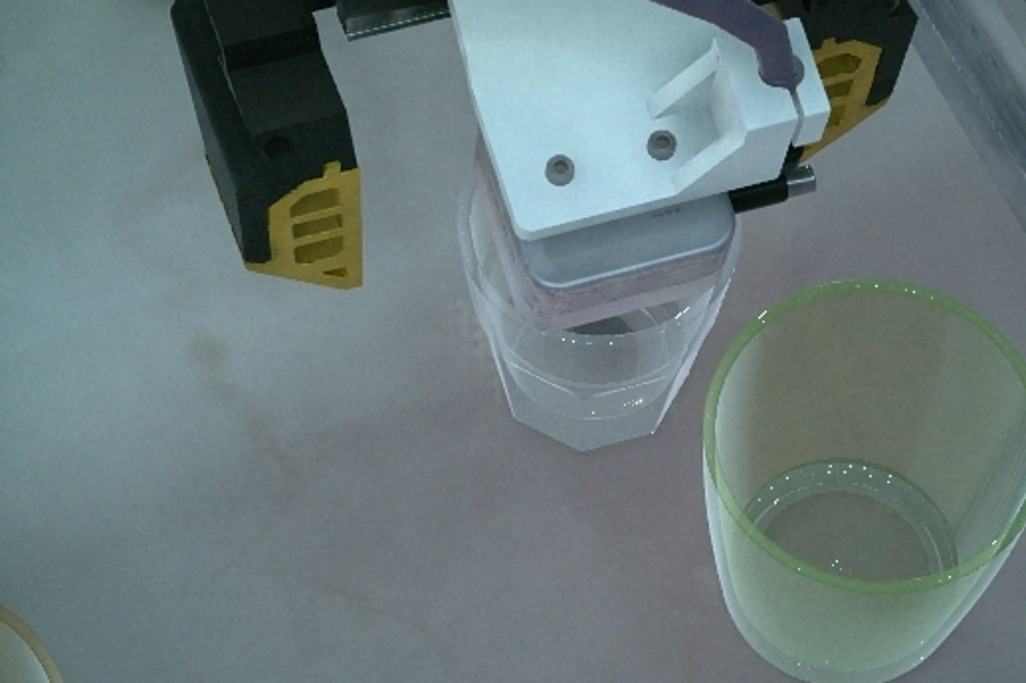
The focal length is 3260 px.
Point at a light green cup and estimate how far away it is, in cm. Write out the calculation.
Location: (874, 563)
Edges: (876, 279), (876, 682)
Size in pixels = 682 - 279 = 403 px
True size ≈ 9.4 cm
Depth = focal length * true size / size in pixels = 3260 * 9.4 / 403 = 76.0 cm
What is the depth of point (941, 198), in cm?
81.3
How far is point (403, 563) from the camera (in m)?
0.764
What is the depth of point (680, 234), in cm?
61.1
